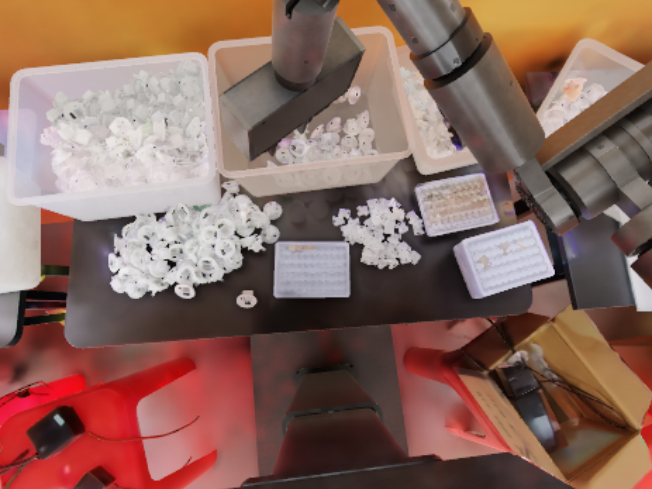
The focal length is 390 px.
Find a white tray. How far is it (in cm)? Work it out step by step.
Position in the image: (510, 267)
Endpoints: (472, 268), (544, 246)
Size in pixels = √((544 - 472)² + (268 - 246)²) = 75 px
Physical size ≈ 13.0 cm
Distance from the camera = focal length · physical size / size in pixels = 390 · 13.0 / 75 = 67.6 cm
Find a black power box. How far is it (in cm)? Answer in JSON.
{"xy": [58, 420], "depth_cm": 82.7}
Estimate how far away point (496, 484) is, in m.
0.252
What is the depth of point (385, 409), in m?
1.283
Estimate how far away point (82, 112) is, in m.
0.630
